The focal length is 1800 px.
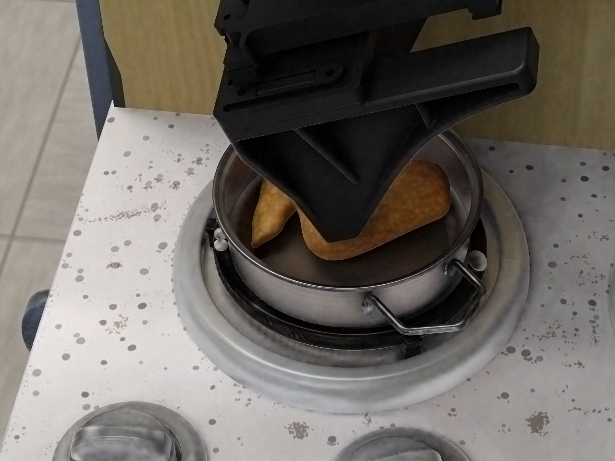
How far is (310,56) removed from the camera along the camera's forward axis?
565mm

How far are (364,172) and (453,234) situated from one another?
0.086 metres

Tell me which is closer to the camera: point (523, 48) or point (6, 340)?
point (523, 48)

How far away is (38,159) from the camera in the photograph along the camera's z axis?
62.47 inches

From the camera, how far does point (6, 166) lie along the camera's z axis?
158.2 centimetres

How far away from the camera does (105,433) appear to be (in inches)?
24.12

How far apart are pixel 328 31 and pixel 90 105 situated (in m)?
1.102

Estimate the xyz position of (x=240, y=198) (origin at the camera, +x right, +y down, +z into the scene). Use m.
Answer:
(-0.025, -0.012, 0.679)

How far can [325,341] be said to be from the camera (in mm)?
644

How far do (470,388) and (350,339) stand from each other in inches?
1.86

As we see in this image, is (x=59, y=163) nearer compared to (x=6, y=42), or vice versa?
(x=59, y=163)

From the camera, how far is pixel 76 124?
1616 millimetres

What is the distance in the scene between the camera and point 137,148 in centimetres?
73.6

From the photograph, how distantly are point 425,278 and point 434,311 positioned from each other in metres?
0.021

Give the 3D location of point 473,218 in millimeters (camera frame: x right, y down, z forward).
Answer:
(59, -4, 640)

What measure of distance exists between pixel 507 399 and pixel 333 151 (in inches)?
4.89

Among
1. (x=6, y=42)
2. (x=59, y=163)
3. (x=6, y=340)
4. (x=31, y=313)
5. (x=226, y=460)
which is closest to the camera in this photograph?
(x=226, y=460)

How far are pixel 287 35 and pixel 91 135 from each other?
3.507 feet

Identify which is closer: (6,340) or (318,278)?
(318,278)

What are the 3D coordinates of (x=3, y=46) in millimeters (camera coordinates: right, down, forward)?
(-284, -172, 1689)

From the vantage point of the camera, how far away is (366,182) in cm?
59.9

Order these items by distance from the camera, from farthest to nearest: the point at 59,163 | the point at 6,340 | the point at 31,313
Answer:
the point at 59,163 > the point at 6,340 > the point at 31,313

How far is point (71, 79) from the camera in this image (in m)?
1.655
